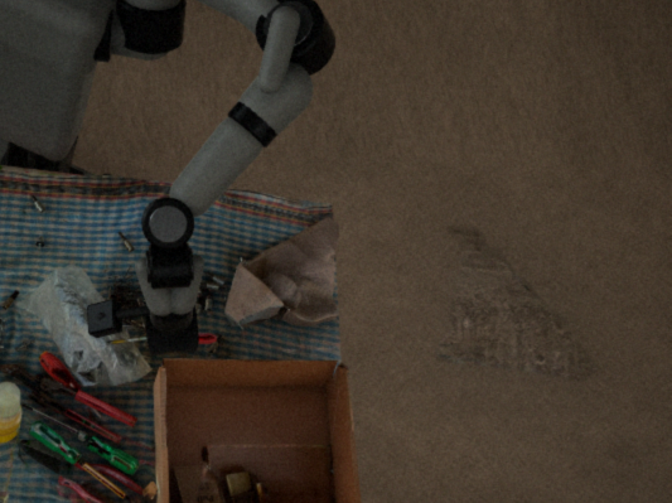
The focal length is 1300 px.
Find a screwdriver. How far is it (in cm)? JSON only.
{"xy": [47, 434], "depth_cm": 178.0}
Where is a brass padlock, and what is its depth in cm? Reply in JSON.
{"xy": [240, 484], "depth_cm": 182.9}
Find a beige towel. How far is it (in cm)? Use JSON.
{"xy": [283, 291], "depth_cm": 196.3}
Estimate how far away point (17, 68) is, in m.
1.88
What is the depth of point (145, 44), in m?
1.76
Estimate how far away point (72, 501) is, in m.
1.78
